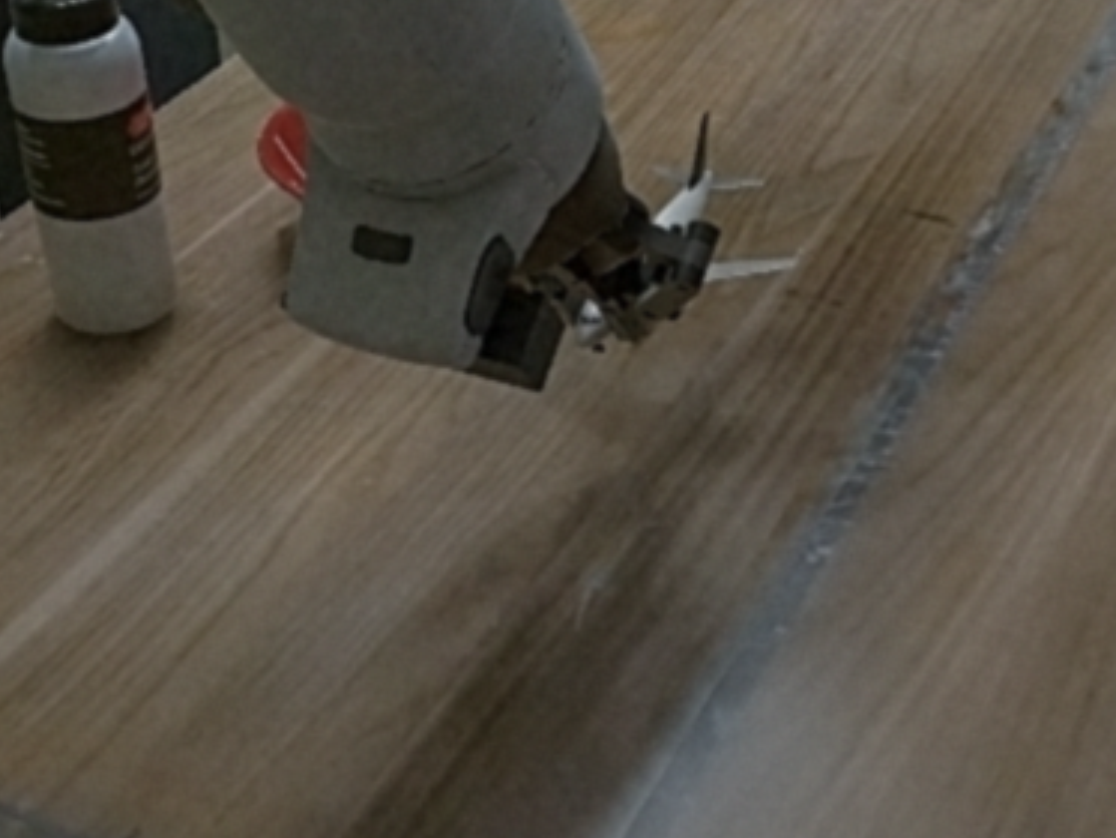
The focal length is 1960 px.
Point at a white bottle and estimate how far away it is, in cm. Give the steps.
Location: (76, 142)
Endpoints: (27, 187), (157, 163)
Apparent span = √((157 − 27)² + (187 − 163)²) = 132 px
Actual span ≈ 6.0 cm
Depth = focal length × actual span / apparent span = 1960 × 6.0 / 132 = 89.1 cm
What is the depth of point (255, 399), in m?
0.888
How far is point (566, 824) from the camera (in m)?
0.675
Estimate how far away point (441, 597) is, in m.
0.773
